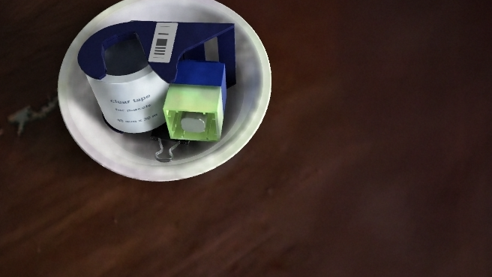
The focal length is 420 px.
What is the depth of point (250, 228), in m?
0.265
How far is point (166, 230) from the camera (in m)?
0.262
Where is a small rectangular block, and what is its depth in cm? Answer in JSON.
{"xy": [200, 76], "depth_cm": 25.5}
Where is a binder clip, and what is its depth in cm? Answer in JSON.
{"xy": [157, 136], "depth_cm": 26.9}
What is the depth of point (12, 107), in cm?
29.3
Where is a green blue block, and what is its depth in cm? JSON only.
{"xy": [202, 112], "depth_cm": 24.0}
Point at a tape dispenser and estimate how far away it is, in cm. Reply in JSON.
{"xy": [123, 73], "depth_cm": 28.5}
